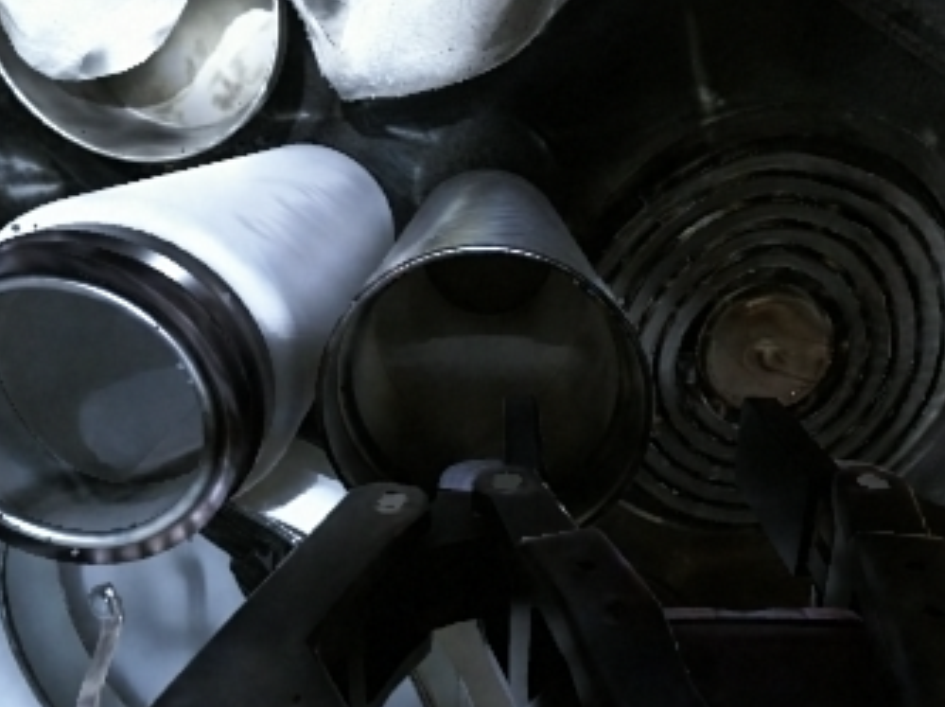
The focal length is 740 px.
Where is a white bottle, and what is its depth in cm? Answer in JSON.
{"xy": [157, 353], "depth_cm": 23.9}
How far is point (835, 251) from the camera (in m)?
0.344
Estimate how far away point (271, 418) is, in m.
0.161
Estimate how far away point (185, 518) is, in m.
0.150
